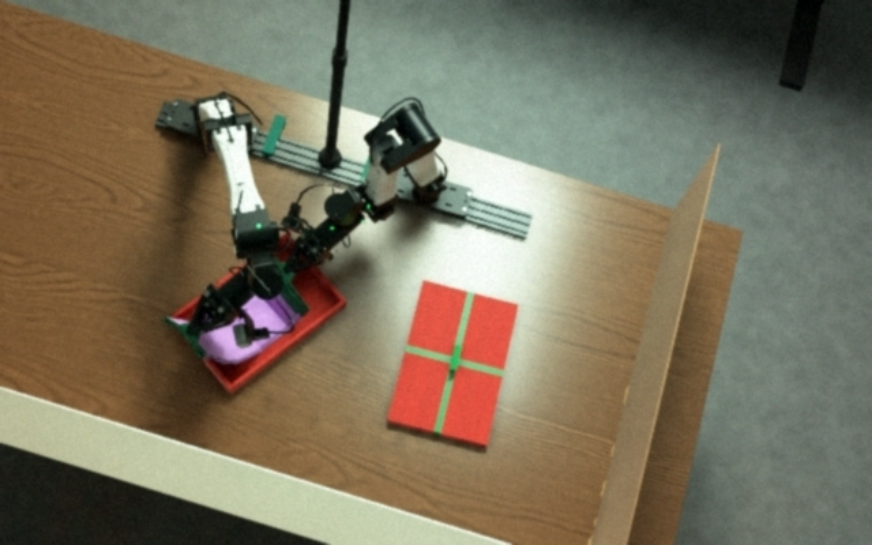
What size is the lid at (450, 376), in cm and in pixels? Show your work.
Real size: about 32.6 cm
Opposite edges: (436, 434), (472, 293)
Size in the image = sqrt((472 - 436)^2 + (434 - 293)^2) = 146 px
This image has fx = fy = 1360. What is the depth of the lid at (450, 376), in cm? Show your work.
Depth = focal length * real size / size in the image = 1360 * 32.6 / 146 = 303.7 cm
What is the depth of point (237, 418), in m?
2.840
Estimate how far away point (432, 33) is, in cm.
407.1
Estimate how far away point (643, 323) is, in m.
3.015
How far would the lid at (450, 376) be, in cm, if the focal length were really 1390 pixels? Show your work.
Depth = focal length * real size / size in the image = 1390 * 32.6 / 146 = 310.4 cm
